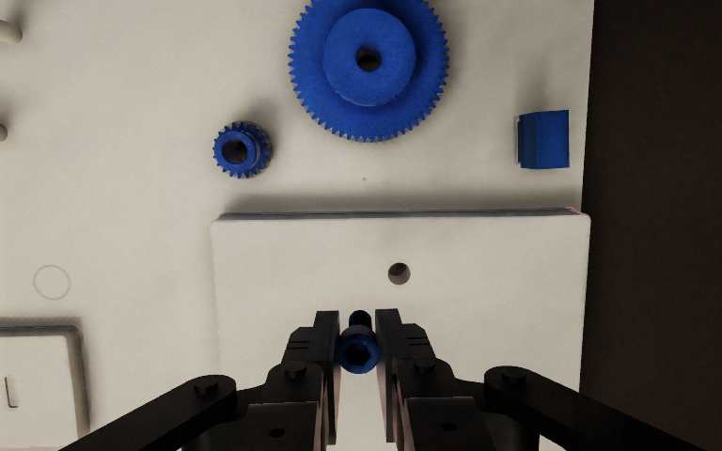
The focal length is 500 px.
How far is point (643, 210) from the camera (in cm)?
21.9
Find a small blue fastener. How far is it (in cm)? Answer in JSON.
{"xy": [358, 361], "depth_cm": 14.8}
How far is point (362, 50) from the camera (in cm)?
18.6
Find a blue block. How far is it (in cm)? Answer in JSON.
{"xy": [537, 146], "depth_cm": 18.1}
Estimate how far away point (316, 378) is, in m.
0.11
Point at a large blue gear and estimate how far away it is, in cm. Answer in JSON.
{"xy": [337, 55], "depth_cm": 18.0}
